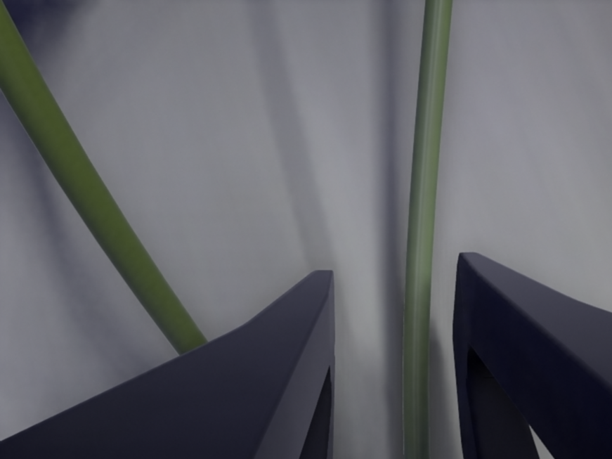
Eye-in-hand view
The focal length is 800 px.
### How far is it, along the gripper's heading, from the fingertips to the spot at (315,35)? A rough figure will do. Say it as you would aloud.
Two inches.

### Where does the spot at (225,324) sit relative to the end effector, in its frame, along all three axes? A rough figure will do. Say it as you would aloud.
One inch to the left, then one inch down, then one inch forward.

### which direction should the robot hand go, and how much, to face the spot at (315,35) straight on
A rough figure will do. Say it as you would aloud.
One inch to the left, then one inch up.

### How much left-right adjustment before the fingers are lined up with the spot at (74,295)? A rough figure will do. Say it as you would aloud.
Two inches to the left.

